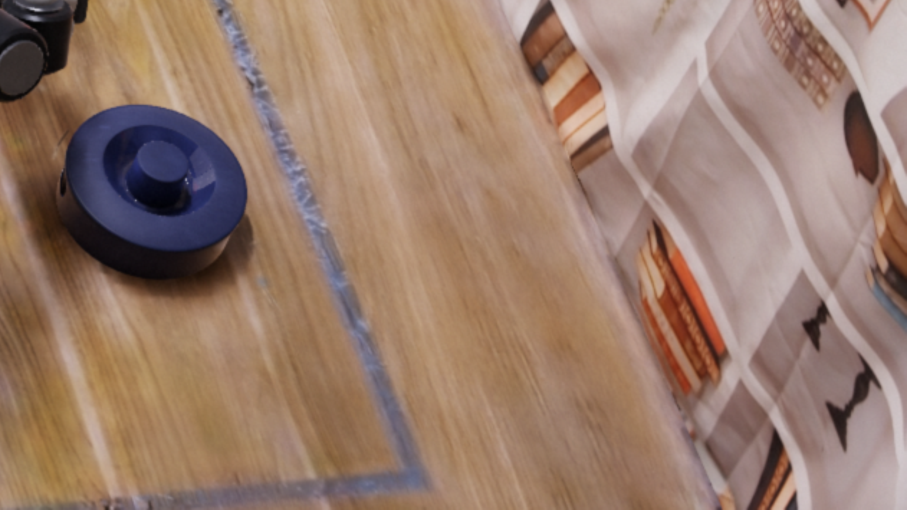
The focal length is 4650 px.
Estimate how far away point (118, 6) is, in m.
4.09
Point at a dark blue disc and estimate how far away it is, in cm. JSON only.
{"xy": [128, 165], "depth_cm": 391.8}
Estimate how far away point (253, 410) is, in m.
3.81
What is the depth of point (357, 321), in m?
3.91
